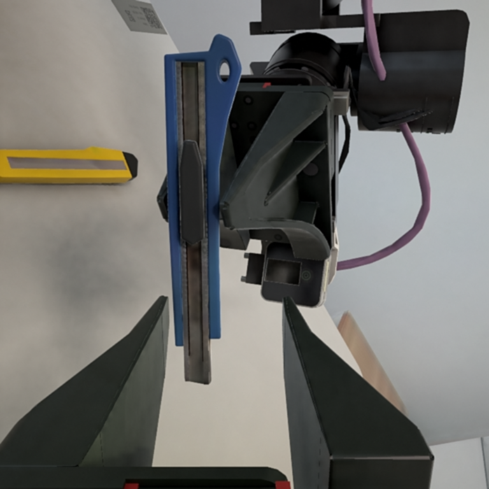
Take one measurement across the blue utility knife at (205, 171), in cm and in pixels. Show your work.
Real span ≈ 12.4 cm
Opposite edges: (202, 51), (211, 381)
Apparent span = √((211 − 202)² + (381 − 51)²) = 330 px
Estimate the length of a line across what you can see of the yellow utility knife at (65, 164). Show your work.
Real span ≈ 2.9 cm
Opposite edges: (65, 149), (65, 183)
Apparent span = 183 − 149 = 34 px
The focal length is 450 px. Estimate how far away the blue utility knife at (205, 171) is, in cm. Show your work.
Depth = focal length × real span ÷ apparent span = 450 × 12.4 ÷ 330 = 16.9 cm
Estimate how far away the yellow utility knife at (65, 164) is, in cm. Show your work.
Depth = focal length × real span ÷ apparent span = 450 × 2.9 ÷ 34 = 38.4 cm
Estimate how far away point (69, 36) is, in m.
0.47
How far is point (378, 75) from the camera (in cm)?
26.9
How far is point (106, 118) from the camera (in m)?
0.47
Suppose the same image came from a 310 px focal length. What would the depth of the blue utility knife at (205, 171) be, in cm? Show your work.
Depth = focal length × real span ÷ apparent span = 310 × 12.4 ÷ 330 = 11.6 cm
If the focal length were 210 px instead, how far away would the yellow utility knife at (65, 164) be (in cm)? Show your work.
Depth = focal length × real span ÷ apparent span = 210 × 2.9 ÷ 34 = 17.9 cm
